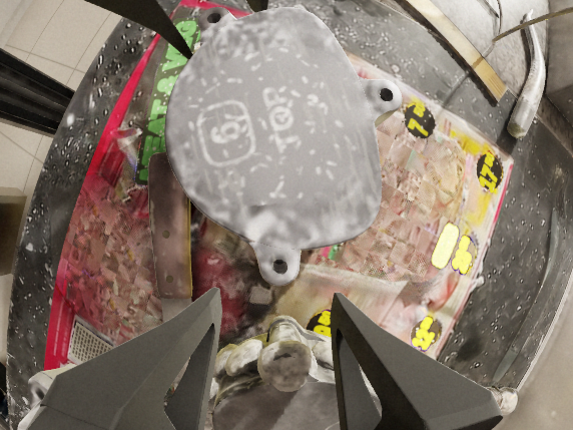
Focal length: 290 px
Estimate the distance between the camera and the olive brown cord at column 546, row 16.
Answer: roughly 0.089 m
Does the yellow strip at column 460, row 44 sit beyond the 0.09 m mark from the camera? Answer yes or no.
Answer: yes
Measured from the camera, is the spot at column 63, row 94 farther than the spot at column 363, row 130? Answer yes or no.
Answer: yes
quick check: the spot at column 505, row 196 or the grey chunky cylinder at column 310, row 152 closer to cam?
Answer: the grey chunky cylinder at column 310, row 152
I'd like to know the distance between the spot at column 436, row 151 and the olive brown cord at column 546, row 16.
Answer: roughly 0.121 m
Estimate, in the real 3D scene, the distance from the yellow strip at column 460, row 44 to the grey chunky cylinder at column 310, row 152.
Answer: roughly 0.180 m
